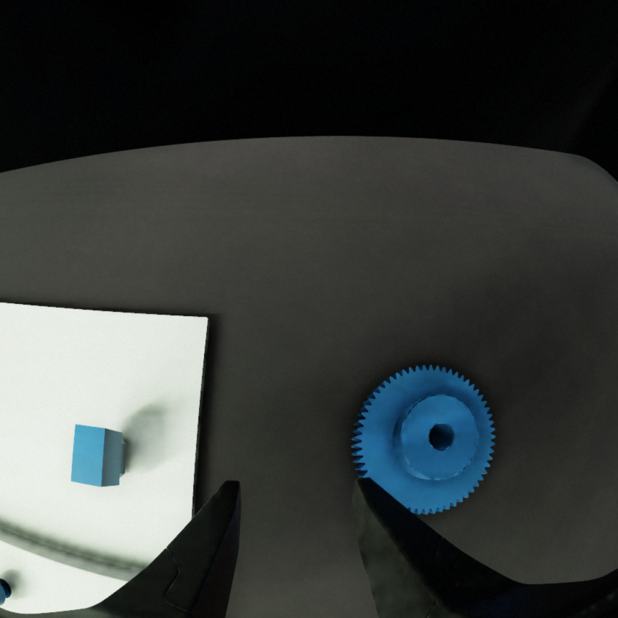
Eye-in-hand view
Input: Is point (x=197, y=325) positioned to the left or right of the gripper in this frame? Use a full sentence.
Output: To grasp point (x=197, y=325), the jaws have to slide left.
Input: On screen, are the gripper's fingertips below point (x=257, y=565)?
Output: No.
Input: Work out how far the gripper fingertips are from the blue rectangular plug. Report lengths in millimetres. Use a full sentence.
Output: Distance from the claw tips to the blue rectangular plug is estimated at 68 mm.
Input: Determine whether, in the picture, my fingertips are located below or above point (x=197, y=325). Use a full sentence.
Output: In the picture, the fingertips are below point (x=197, y=325).
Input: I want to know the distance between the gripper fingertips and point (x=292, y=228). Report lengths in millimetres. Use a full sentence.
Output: Distance from the claw tips to point (x=292, y=228) is estimated at 128 mm.
